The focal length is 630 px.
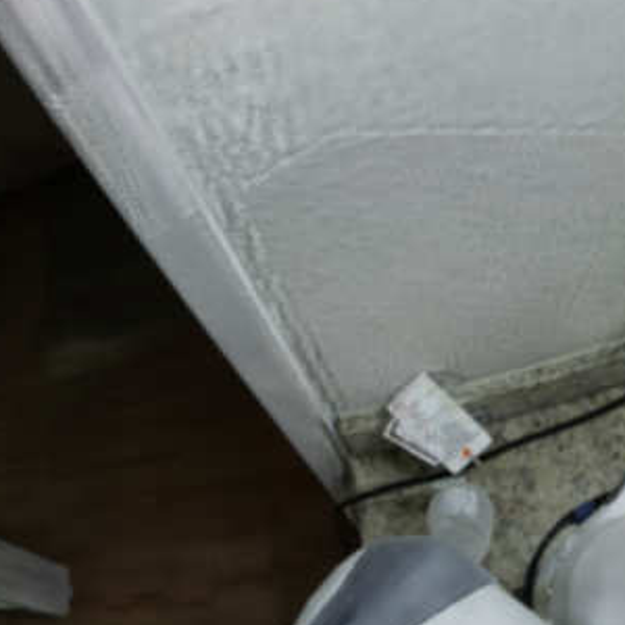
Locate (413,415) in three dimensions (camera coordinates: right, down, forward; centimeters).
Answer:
(9.4, 9.5, 57.2)

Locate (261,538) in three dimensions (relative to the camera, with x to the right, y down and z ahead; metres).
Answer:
(-0.122, 0.570, 1.514)

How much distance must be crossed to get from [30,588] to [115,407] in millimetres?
632

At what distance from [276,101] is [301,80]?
18 mm

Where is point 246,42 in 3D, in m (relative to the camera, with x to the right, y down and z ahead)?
(-0.030, -0.132, 0.288)

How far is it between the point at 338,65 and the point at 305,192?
3.61 inches

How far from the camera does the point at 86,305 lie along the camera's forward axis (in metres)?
2.110

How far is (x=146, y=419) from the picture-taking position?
179.1cm

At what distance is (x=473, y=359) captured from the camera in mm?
579

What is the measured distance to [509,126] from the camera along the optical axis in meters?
0.353

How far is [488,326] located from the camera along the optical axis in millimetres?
534

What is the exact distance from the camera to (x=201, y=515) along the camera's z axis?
1586 mm

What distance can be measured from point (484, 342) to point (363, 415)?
0.475 ft

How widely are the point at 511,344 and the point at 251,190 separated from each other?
314 mm

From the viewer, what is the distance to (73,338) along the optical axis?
204.1 cm

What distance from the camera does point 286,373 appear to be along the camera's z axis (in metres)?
0.528

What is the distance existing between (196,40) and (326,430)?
1.429 feet

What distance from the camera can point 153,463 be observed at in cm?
170.6
